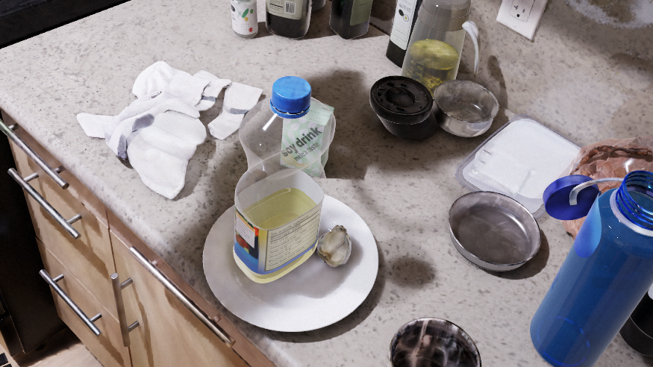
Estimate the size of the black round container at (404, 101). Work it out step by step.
Actual size ≈ 11.2 cm
Edge pixels: (396, 75), (409, 140)
Size in the image = sqrt((409 - 396)^2 + (140 - 75)^2) = 66 px
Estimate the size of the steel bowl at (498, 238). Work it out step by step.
Actual size ≈ 12.8 cm
Edge pixels: (459, 197), (524, 262)
Size in the image = sqrt((524 - 459)^2 + (262 - 197)^2) = 92 px
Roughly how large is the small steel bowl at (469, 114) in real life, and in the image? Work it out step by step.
Actual size ≈ 10.7 cm
Edge pixels: (433, 93), (491, 122)
Size in the image = sqrt((491 - 433)^2 + (122 - 93)^2) = 65 px
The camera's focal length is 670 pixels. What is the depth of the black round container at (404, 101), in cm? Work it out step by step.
Depth = focal length * actual size / size in the image = 670 * 11.2 / 66 = 113.7 cm
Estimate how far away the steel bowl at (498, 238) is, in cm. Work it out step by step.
Depth = focal length * actual size / size in the image = 670 * 12.8 / 92 = 93.2 cm
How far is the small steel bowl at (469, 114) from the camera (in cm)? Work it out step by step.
Depth = focal length * actual size / size in the image = 670 * 10.7 / 65 = 110.3 cm
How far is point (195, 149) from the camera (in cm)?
94.7
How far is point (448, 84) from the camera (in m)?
1.147
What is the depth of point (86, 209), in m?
1.091
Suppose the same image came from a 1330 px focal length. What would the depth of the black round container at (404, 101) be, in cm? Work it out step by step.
Depth = focal length * actual size / size in the image = 1330 * 11.2 / 66 = 225.7 cm
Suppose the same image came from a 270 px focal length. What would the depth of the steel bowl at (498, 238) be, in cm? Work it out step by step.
Depth = focal length * actual size / size in the image = 270 * 12.8 / 92 = 37.6 cm
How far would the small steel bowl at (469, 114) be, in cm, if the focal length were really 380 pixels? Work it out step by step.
Depth = focal length * actual size / size in the image = 380 * 10.7 / 65 = 62.6 cm
